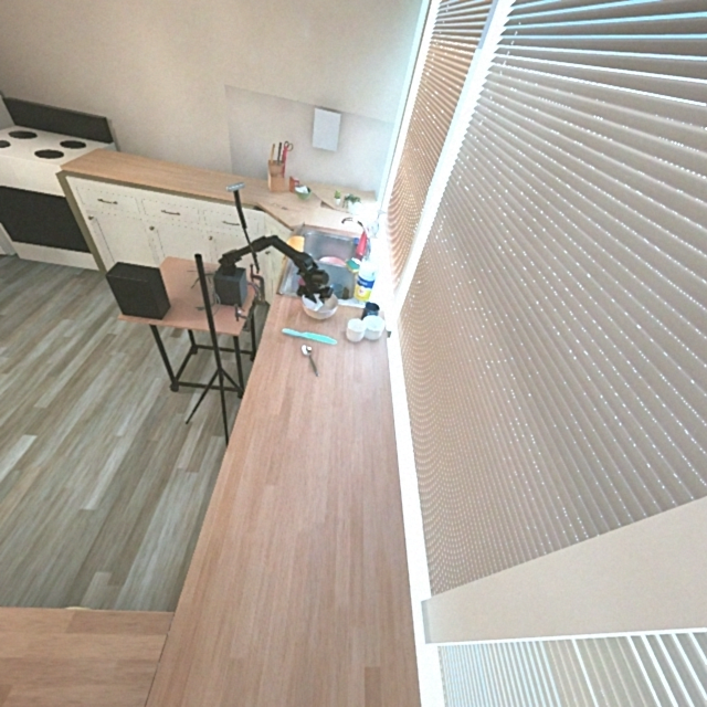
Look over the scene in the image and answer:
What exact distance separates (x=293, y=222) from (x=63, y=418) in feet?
6.538

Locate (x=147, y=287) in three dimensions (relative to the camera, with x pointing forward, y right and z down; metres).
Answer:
(1.497, -0.987, -0.315)

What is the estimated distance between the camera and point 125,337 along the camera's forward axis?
2496 millimetres

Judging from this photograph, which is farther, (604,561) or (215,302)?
(215,302)

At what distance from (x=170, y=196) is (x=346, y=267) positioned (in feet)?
4.820

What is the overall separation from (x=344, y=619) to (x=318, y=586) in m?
0.104

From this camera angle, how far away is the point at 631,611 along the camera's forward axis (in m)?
0.382

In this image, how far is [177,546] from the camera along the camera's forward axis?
1.632 meters

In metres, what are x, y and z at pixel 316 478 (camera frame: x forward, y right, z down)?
(1.099, -0.130, 0.441)

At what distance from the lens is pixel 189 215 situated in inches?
95.98

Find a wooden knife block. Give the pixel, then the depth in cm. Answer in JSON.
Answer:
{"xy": [278, 183], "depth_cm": 261.9}

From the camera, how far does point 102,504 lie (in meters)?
1.700

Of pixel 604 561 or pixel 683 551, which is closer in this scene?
pixel 683 551

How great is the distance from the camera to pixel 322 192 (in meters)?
2.833

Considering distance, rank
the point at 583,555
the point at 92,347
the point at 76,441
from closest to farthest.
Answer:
the point at 583,555 → the point at 76,441 → the point at 92,347

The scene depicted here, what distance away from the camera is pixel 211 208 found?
2393mm

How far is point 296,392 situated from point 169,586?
1.178 metres

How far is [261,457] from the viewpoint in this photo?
3.657ft
